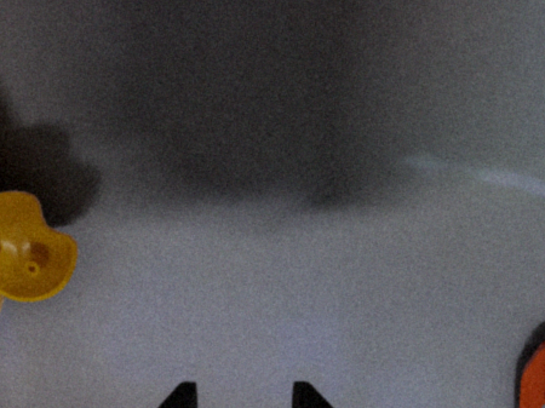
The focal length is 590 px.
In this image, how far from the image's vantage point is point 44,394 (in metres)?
0.195

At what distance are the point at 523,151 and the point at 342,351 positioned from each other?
7.5 cm

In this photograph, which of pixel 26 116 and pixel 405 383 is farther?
pixel 405 383

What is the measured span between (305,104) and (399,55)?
0.081 feet

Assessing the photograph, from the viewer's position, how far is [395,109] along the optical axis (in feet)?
0.494

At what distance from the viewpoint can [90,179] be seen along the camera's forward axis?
164mm

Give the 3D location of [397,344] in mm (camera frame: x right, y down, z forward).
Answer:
(37, 42, 175)

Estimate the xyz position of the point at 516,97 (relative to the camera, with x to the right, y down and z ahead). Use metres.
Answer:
(0.058, -0.025, 0.147)

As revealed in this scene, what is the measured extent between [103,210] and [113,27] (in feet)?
0.164

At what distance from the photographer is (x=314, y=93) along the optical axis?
0.151 m

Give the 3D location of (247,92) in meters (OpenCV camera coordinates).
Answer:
(-0.006, -0.028, 0.152)

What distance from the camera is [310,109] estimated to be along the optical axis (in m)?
0.152

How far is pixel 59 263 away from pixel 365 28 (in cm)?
9.5

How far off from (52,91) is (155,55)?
3.0 centimetres

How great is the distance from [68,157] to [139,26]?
0.042 metres

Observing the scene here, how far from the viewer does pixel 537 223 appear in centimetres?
15.8

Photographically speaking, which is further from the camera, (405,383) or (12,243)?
(405,383)

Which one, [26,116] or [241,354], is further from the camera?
[241,354]

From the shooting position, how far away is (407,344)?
0.175m

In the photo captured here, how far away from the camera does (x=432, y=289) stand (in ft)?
0.551

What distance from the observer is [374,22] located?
0.144 m
